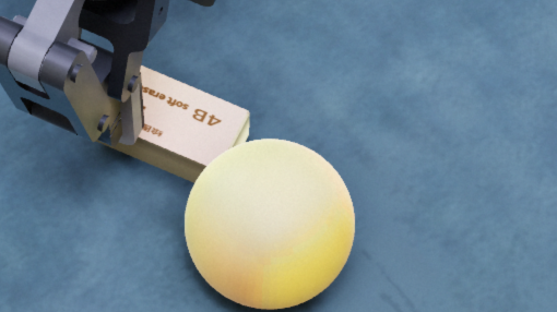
Question: need width of the smooth yellow ovoid
Answer: The width across the smooth yellow ovoid works out to 5.0 centimetres.

